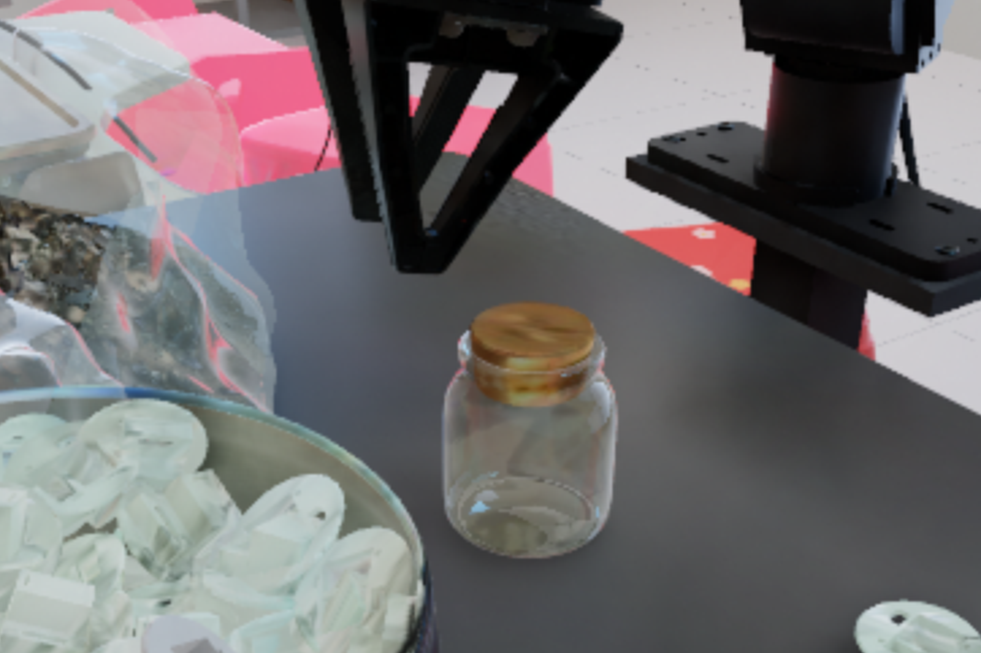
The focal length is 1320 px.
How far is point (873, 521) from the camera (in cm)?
42.6
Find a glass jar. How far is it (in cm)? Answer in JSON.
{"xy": [556, 434], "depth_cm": 38.5}
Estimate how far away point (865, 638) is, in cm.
35.3
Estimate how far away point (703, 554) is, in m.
0.411
